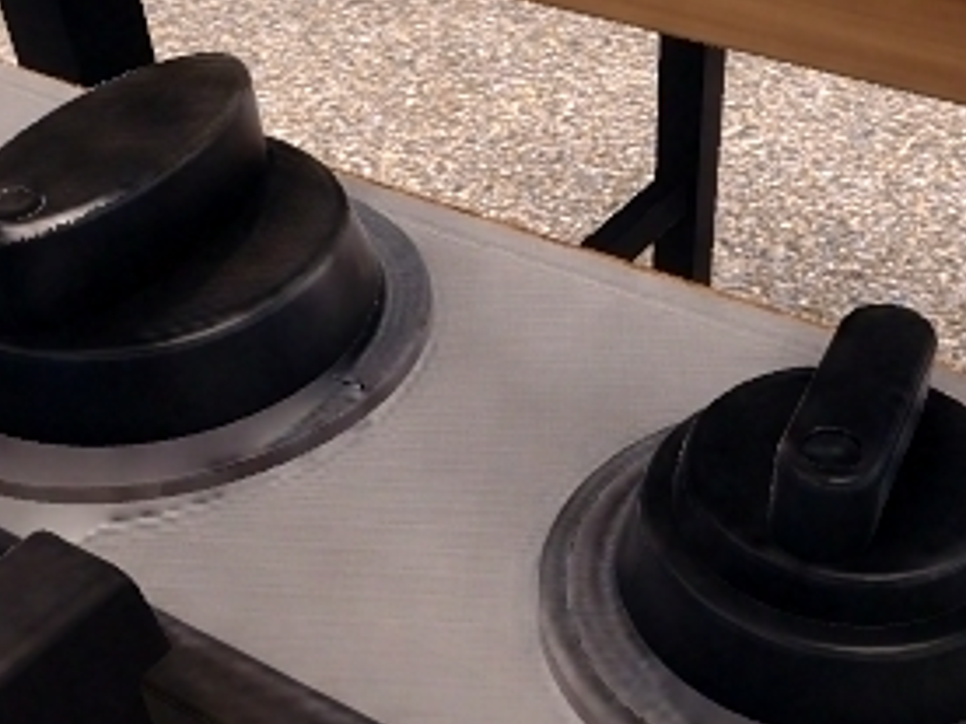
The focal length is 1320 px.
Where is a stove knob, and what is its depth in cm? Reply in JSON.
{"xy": [106, 243], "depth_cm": 12.2}
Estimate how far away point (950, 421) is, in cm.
10.6
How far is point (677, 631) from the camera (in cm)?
10.2
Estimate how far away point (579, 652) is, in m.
0.107
